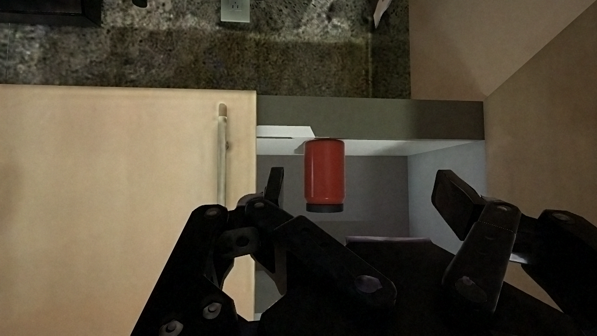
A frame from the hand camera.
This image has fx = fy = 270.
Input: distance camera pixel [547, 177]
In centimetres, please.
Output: 27.8 cm
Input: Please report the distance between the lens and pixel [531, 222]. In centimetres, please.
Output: 10.9 cm
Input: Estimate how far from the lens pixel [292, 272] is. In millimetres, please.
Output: 97 mm
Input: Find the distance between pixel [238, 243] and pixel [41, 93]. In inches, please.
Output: 18.1 in
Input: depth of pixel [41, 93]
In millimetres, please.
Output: 384 mm
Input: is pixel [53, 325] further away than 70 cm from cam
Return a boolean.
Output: false
